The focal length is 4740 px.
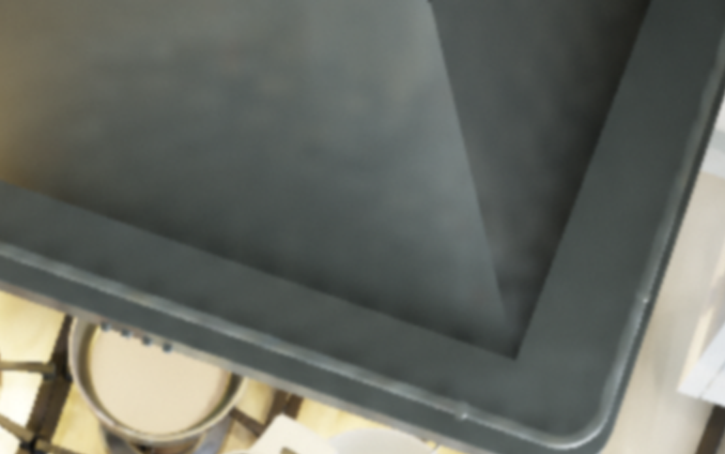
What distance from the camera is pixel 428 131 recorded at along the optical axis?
3.640 meters

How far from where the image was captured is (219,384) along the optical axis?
4556 mm

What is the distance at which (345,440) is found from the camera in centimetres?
451.2

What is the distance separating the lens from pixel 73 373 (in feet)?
14.600

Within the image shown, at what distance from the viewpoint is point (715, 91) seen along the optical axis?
12.534 feet

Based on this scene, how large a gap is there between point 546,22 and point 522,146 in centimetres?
10.0

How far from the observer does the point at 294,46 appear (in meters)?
3.611

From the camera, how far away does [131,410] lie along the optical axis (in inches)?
179.01

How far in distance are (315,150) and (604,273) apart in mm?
283

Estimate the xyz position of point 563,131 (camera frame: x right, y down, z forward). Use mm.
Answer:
(161, -76, 3786)

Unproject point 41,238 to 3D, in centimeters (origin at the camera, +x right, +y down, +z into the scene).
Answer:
(-25.7, 0.9, 380.6)

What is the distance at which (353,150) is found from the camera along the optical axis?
3.678 m

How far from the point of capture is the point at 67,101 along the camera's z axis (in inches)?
146.66

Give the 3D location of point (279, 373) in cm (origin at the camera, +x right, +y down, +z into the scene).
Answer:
(-6.7, 11.7, 379.5)
